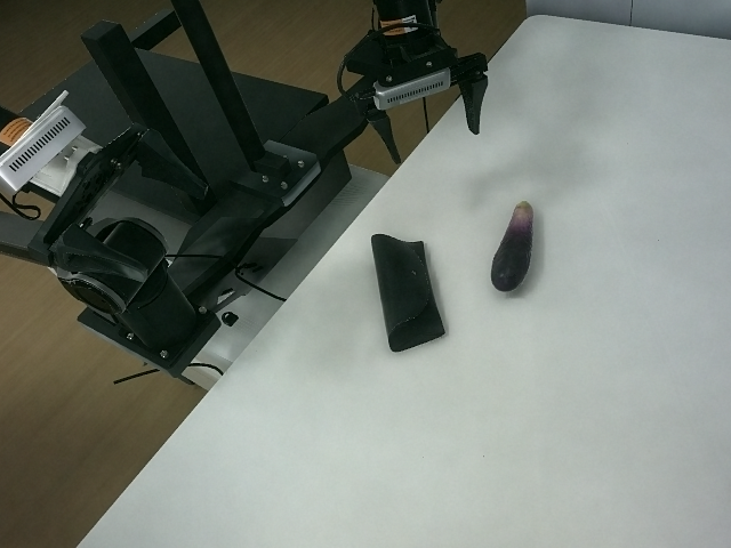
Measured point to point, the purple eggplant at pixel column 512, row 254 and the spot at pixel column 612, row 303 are 13 centimeters apart.
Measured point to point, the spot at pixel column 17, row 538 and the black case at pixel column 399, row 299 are 136 centimeters apart.
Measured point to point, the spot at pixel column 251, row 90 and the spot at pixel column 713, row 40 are 81 centimeters apart.
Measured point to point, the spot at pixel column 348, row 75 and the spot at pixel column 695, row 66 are 177 centimeters apart.
